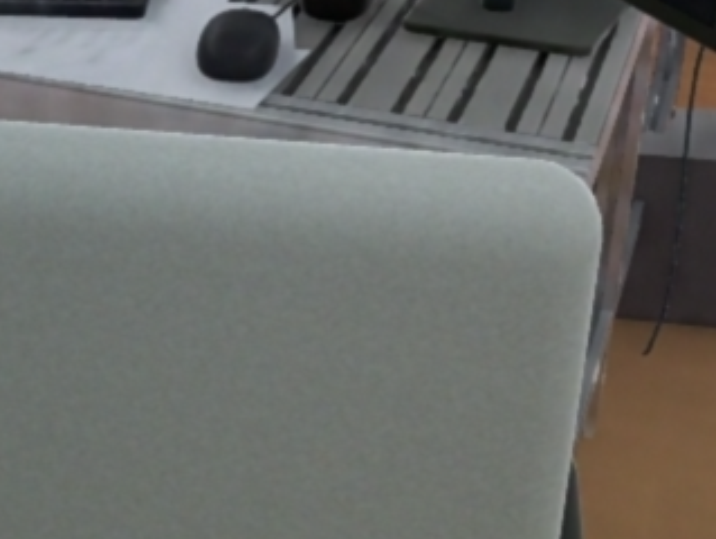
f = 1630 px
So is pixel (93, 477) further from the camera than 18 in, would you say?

yes

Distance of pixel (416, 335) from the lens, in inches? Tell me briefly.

Looks like 23.0 in.

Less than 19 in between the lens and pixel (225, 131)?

no

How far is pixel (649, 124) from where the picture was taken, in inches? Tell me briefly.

Maybe 96.2 in.

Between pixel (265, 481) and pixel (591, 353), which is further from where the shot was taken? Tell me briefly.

Pixel (591, 353), I'd say.

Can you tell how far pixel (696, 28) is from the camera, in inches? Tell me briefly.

It's about 42.5 in away.

